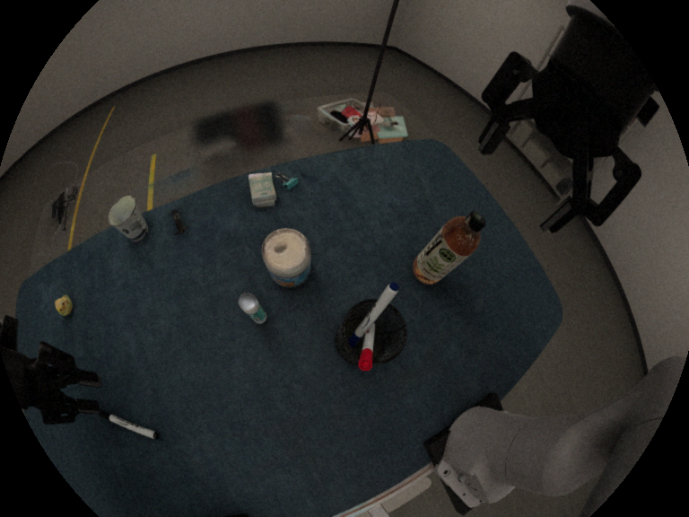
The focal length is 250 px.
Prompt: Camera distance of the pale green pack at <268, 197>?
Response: 48.4 cm

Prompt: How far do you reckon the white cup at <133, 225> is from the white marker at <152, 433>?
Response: 38.8 cm

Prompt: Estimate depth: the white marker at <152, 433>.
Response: 24.3 cm

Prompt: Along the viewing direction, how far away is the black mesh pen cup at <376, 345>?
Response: 39.8 cm

